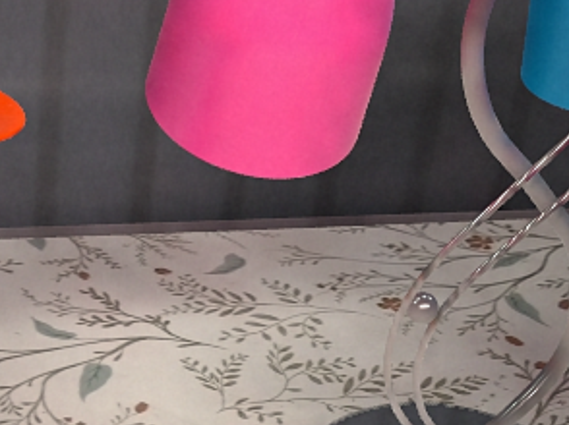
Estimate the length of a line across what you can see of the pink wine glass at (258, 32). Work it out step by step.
True span ≈ 7.7 cm
Edges: (168, 6), (379, 68)
Span in pixels = √((379 - 168)² + (68 - 6)²) = 220 px
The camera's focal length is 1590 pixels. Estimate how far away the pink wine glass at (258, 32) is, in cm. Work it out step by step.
Distance = focal length · true span / span in pixels = 1590 · 7.7 / 220 = 55.6 cm
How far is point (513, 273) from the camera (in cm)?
88.8
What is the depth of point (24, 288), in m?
0.844
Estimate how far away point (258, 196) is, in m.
0.953
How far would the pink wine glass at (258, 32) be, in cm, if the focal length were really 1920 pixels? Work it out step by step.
Distance = focal length · true span / span in pixels = 1920 · 7.7 / 220 = 67.2 cm
